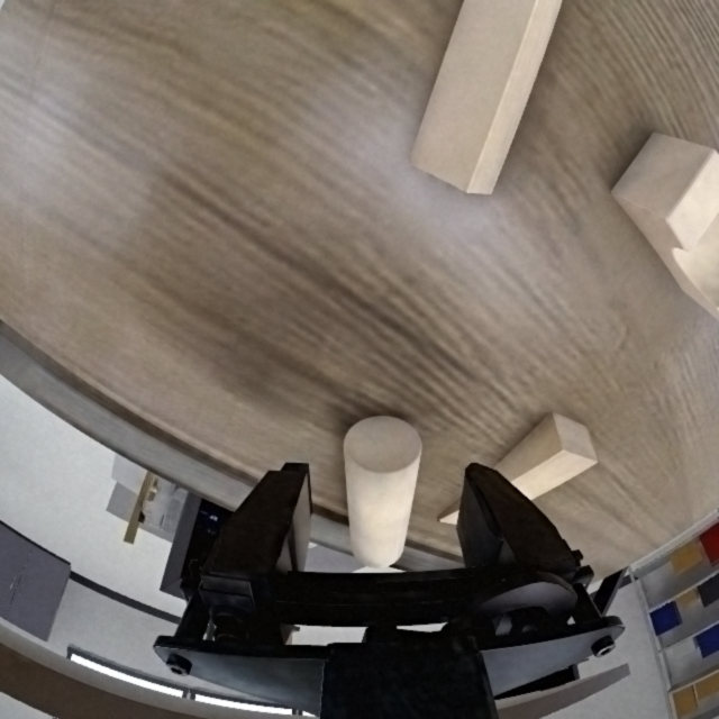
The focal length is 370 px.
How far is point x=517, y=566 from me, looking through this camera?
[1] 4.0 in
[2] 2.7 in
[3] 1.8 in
2
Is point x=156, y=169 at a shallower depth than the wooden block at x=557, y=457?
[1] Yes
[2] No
1
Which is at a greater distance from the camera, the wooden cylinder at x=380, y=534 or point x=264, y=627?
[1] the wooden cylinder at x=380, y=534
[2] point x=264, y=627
1
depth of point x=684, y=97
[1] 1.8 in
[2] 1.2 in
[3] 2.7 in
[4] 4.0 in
3
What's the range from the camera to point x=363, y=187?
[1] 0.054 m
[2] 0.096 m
2
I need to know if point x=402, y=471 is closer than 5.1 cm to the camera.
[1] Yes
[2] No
2
